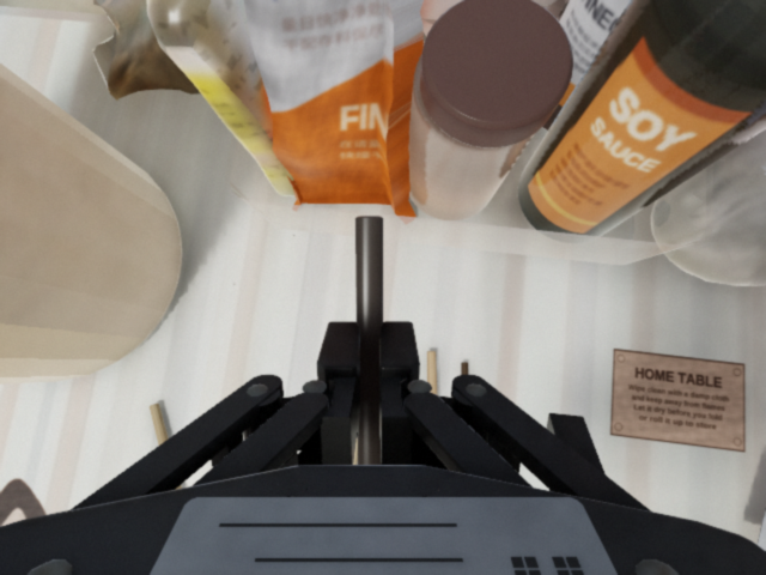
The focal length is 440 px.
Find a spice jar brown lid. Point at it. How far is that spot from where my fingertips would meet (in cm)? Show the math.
Where the fingertips would meet: pixel (370, 348), depth ≈ 10.9 cm
Spice jar brown lid: pixel (482, 108), depth ≈ 16.2 cm
Ahead = object depth - fingertip depth = 16.2 - 10.9 = 5.3 cm
Right of the fingertips ≈ 4.0 cm
Down from the fingertips ≈ -8.2 cm
Total distance = √(ahead² + right² + down²) = √(5.3² + 4.0² + (-8.2)²) = 10.6 cm
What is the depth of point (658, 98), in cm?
14.4
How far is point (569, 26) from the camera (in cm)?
22.1
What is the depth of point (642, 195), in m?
0.20
